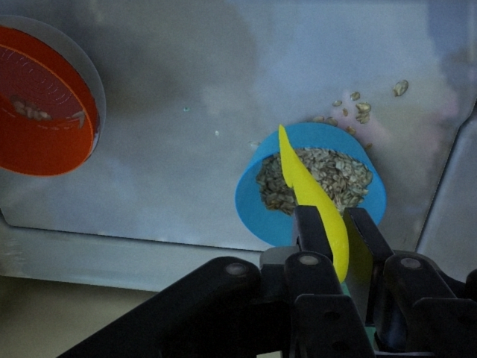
the bowl at pixel (65, 48) side-to-side offset from the jaws (centimetres) ... 14 left
